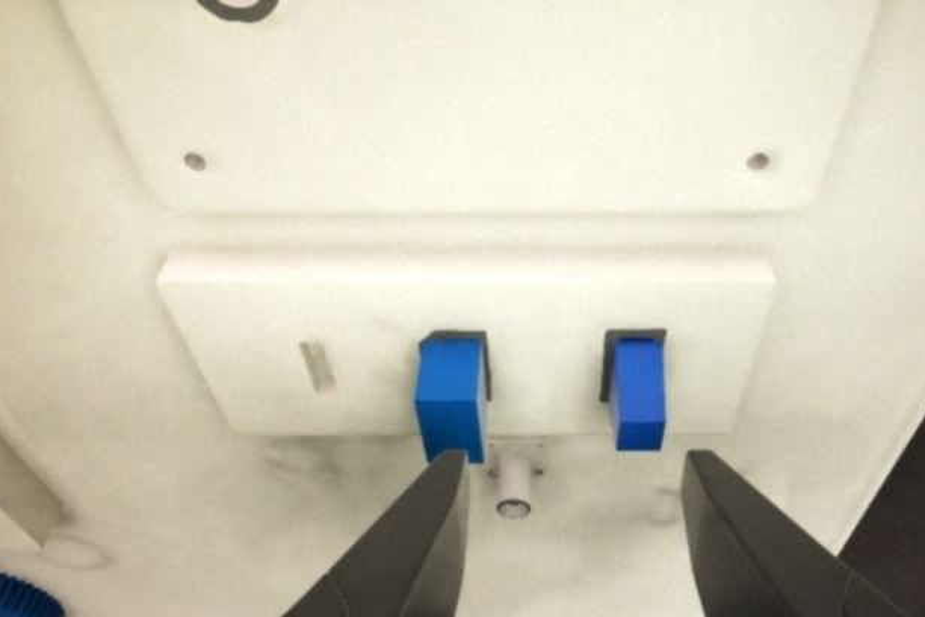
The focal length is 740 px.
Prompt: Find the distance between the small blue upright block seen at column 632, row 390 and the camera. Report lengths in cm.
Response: It's 14.3 cm away.

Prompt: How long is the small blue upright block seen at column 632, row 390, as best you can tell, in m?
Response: Looks like 0.022 m.

